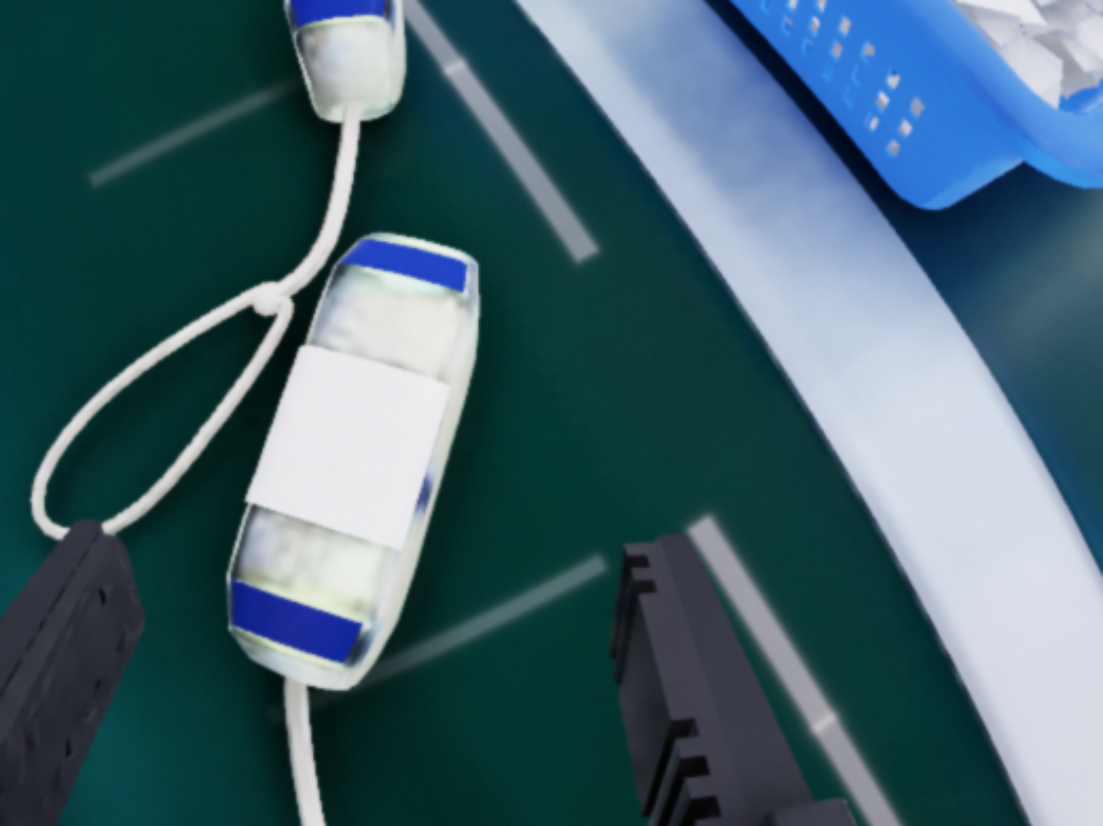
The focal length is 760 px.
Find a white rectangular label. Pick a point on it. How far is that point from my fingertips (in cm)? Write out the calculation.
Where the fingertips would meet: pixel (371, 596), depth ≈ 8.0 cm
White rectangular label: pixel (322, 467), depth ≈ 12.1 cm
Ahead = object depth - fingertip depth = 12.1 - 8.0 = 4.1 cm
Right of the fingertips ≈ -1.3 cm
Down from the fingertips ≈ -0.6 cm
Distance = sqrt(ahead^2 + right^2 + down^2) = sqrt(4.1^2 + (-1.3)^2 + (-0.6)^2) = 4.3 cm
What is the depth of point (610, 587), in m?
0.147
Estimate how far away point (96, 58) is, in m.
0.208
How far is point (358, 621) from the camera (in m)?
0.112
